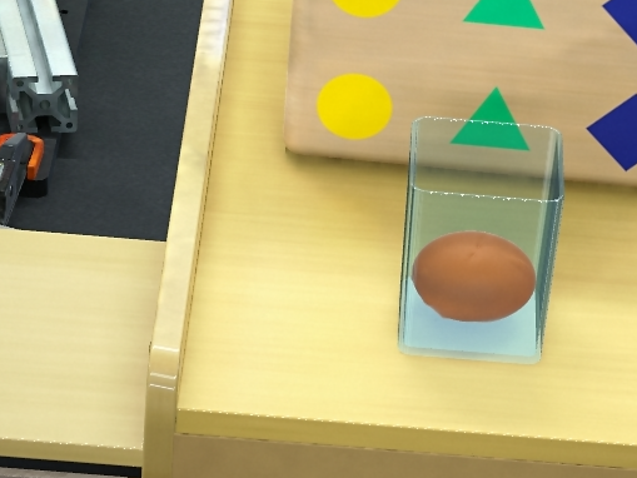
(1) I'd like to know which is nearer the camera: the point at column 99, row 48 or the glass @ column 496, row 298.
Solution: the glass @ column 496, row 298
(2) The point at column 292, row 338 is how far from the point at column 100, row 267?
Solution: ~0.4 feet
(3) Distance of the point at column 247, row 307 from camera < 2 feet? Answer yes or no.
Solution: no
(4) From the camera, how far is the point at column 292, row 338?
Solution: ~4.3 feet
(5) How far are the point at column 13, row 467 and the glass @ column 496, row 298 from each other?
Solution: ~0.7 feet
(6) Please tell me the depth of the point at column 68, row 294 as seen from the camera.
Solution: ~4.5 feet
